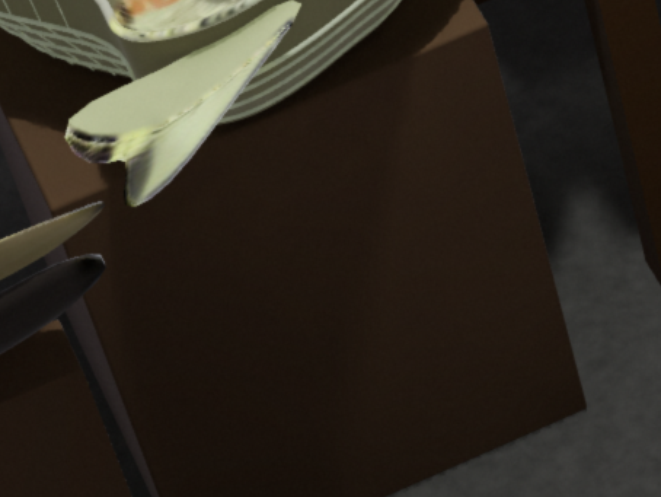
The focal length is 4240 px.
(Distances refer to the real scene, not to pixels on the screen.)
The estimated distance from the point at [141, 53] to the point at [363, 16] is 0.22 m.
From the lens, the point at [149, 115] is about 3.34 m away.
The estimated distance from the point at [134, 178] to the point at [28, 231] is 0.14 m.
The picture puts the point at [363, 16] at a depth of 3.50 m.
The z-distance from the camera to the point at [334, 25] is 3.45 m.
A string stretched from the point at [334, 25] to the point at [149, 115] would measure 0.20 m.
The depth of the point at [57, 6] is 3.47 m.
